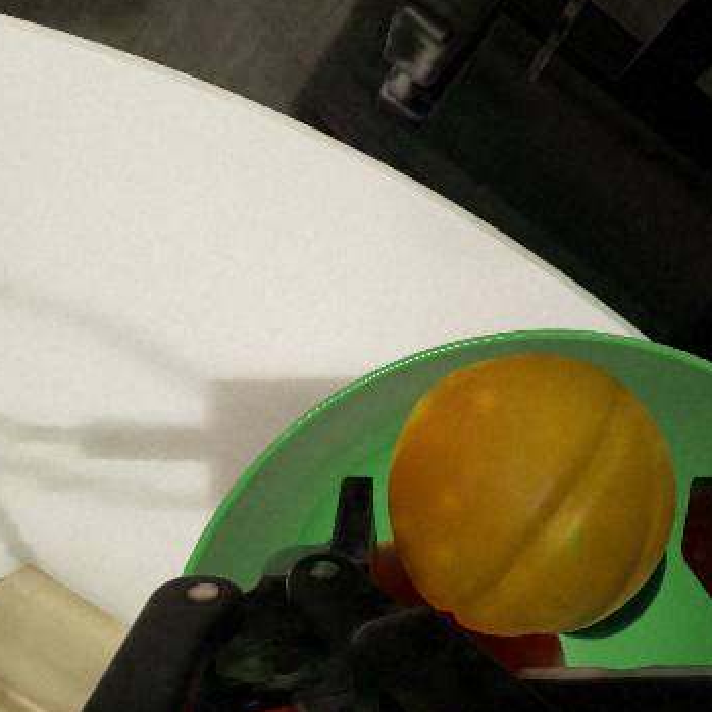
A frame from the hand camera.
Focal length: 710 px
- I'd like the distance from the camera to the point at [213, 351]. (in centimetres) No need to be exact.
- 22 cm
- Give me the depth of the yellow fruit at [531, 486]. (in centimetres) No need to be exact.
- 12 cm
- Tell me the distance from the viewpoint to the point at [119, 376]. (in centimetres) No need to be exact.
- 22 cm
- Is the point at [276, 690] in front of the point at [598, 156], as seen from the camera? Return a boolean.
- True
- Depth-wise, the point at [143, 9] or the point at [84, 205]: which comes first?
- The point at [84, 205]
